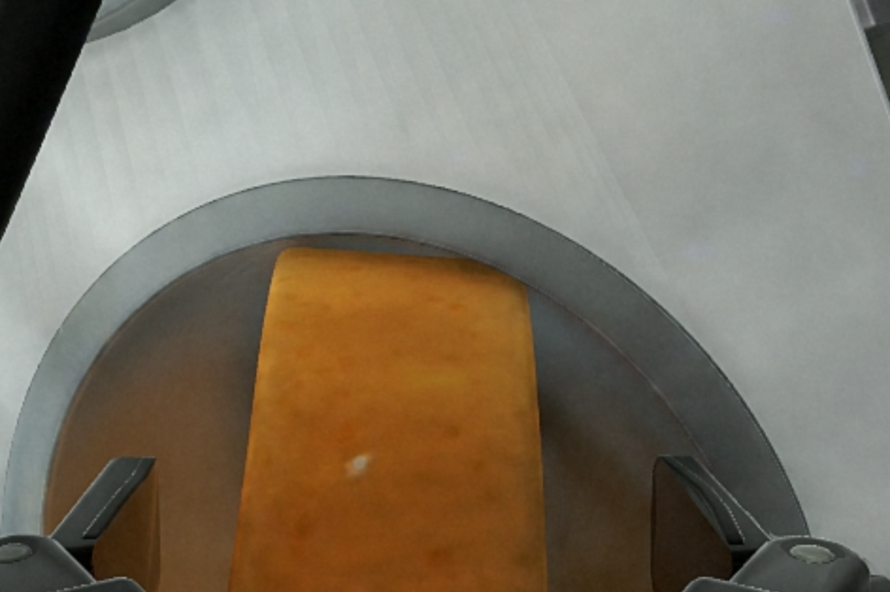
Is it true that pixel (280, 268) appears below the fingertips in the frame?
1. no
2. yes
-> 1.
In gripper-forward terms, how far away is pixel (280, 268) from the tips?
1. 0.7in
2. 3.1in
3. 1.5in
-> 1.
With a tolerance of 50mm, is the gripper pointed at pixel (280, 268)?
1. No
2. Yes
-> 2.
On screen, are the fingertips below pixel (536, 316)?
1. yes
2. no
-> 1.
